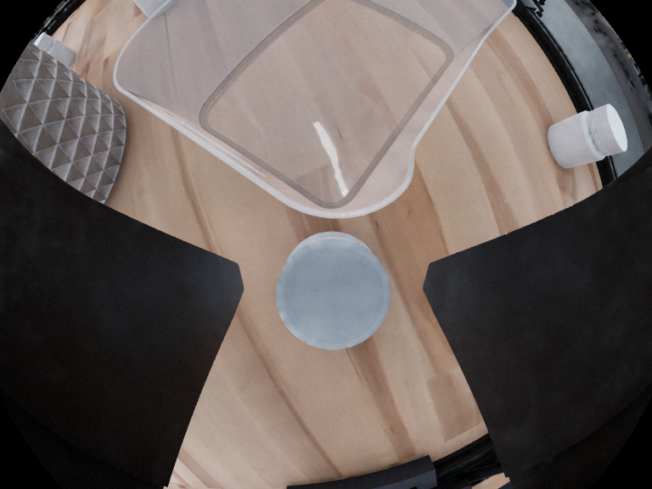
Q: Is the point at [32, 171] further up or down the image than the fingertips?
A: Up.
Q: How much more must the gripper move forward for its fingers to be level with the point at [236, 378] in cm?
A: 1.9 centimeters.
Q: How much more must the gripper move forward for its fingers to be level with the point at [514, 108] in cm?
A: 11.4 centimeters.
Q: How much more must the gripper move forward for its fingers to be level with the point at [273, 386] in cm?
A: 1.7 centimeters.
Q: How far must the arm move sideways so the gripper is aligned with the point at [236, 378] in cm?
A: Left: 6.8 centimeters.
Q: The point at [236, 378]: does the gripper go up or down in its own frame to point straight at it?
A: Down.
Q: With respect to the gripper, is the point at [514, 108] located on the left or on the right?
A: Right.
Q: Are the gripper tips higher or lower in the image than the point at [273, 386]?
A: Higher.
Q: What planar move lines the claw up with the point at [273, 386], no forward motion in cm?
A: Left: 4.0 centimeters, down: 11.3 centimeters.
